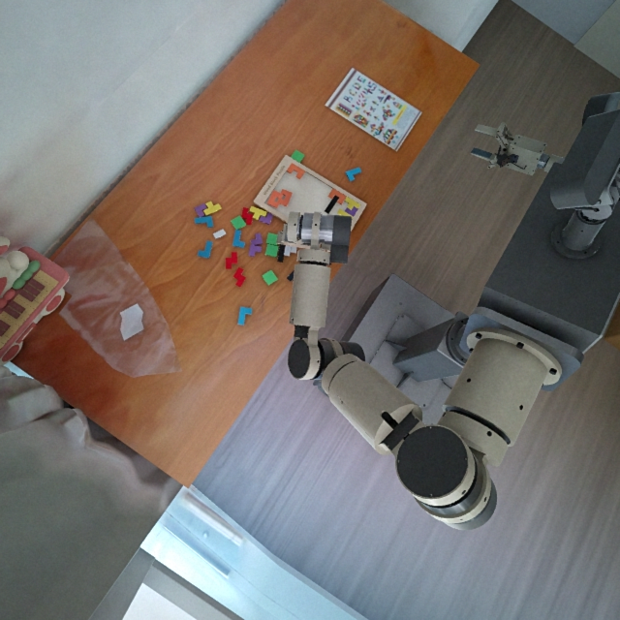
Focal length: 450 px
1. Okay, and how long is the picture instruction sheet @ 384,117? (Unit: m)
0.25
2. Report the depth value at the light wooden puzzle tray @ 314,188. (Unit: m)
1.24
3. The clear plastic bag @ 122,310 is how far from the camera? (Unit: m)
1.08
